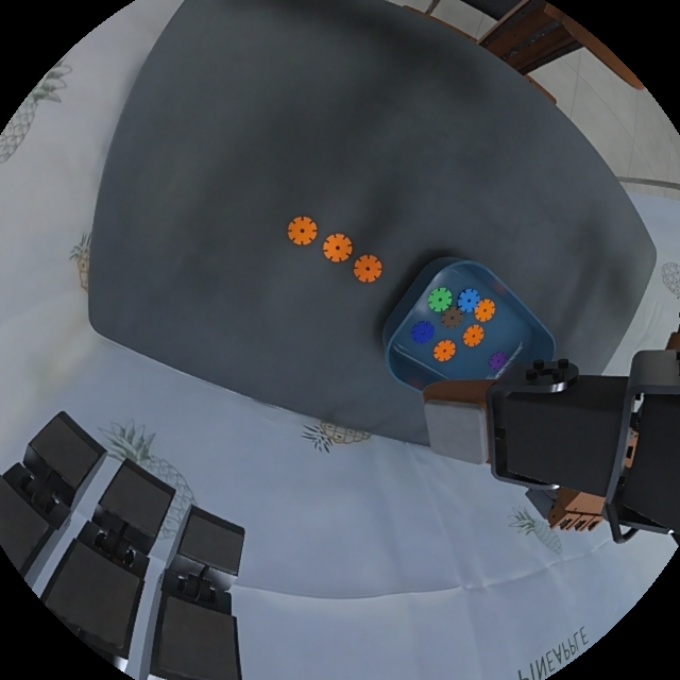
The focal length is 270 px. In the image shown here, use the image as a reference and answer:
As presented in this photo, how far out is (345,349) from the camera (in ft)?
1.171

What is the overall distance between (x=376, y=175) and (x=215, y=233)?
19.7cm

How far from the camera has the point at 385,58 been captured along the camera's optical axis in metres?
0.192

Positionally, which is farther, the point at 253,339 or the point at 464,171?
the point at 253,339

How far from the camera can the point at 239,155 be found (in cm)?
24.4

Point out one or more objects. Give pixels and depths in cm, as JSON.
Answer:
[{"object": "orange snowflake block", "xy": [372, 266], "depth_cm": 30.7}, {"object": "blue storage tray", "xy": [519, 330], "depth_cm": 35.0}]

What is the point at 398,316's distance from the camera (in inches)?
11.57

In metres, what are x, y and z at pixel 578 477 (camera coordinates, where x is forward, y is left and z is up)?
(0.047, -0.064, -0.037)

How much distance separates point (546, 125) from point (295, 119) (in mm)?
336

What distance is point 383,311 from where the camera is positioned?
0.335 m

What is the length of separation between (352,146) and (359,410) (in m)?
0.356

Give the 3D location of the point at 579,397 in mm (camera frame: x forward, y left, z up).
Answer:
(49, -60, -15)

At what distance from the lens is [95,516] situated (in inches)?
2.44

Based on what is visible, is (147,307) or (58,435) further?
(147,307)

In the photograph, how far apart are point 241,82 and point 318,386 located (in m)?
0.413

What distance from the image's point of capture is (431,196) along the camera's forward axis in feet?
0.892

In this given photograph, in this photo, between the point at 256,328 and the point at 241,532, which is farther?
the point at 256,328

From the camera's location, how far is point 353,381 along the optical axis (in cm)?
38.1
